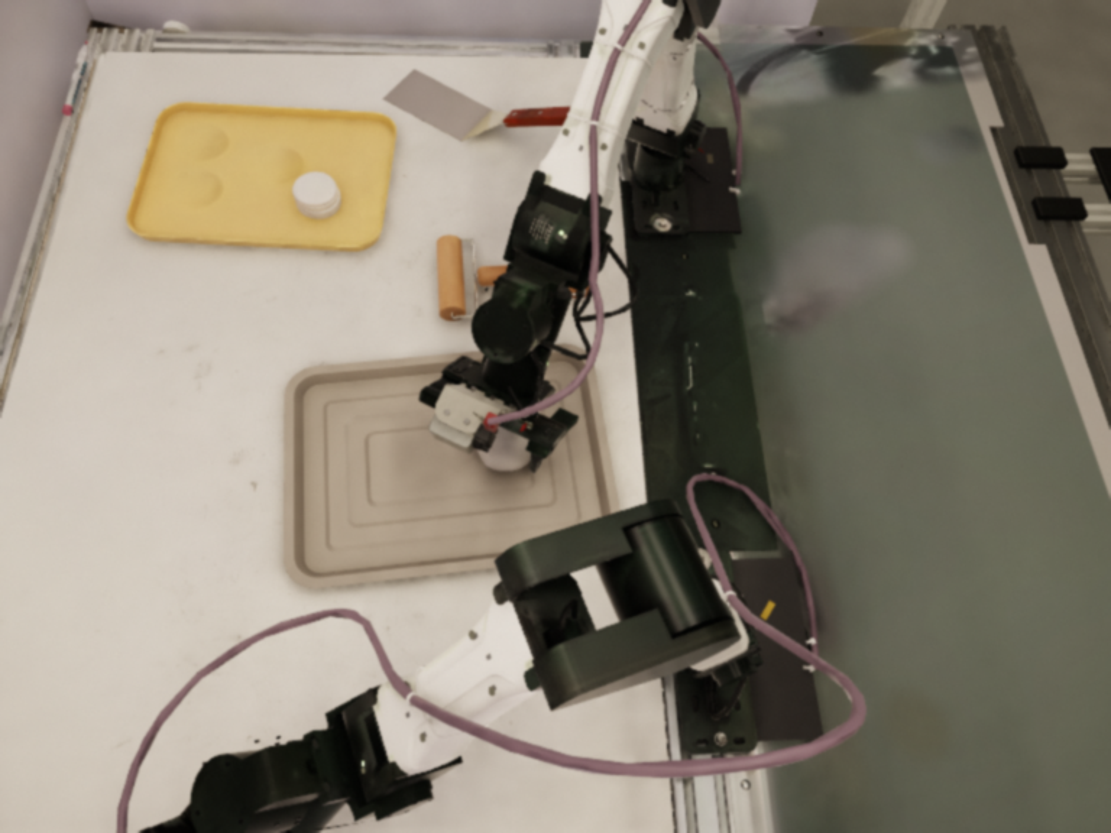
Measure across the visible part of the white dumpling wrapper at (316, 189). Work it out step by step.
True span ~ 5.5 cm
Edge pixels: (292, 189), (337, 189)
Apparent span = 337 - 292 = 45 px
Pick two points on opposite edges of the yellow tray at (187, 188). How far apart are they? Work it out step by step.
True span ~ 31.5 cm
Edge pixels: (140, 169), (389, 183)
Apparent span = sqrt((389 - 140)**2 + (183 - 169)**2) = 249 px
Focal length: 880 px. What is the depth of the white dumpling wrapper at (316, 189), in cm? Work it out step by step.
Depth = focal length * true span / apparent span = 880 * 5.5 / 45 = 107.6 cm
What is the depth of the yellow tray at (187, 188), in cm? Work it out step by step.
Depth = focal length * true span / apparent span = 880 * 31.5 / 249 = 111.3 cm
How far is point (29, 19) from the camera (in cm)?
109.7
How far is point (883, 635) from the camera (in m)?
0.894
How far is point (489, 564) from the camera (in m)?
0.899
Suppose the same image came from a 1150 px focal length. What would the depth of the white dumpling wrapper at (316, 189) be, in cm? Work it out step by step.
Depth = focal length * true span / apparent span = 1150 * 5.5 / 45 = 140.6 cm
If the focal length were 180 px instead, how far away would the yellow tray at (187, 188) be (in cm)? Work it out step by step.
Depth = focal length * true span / apparent span = 180 * 31.5 / 249 = 22.8 cm
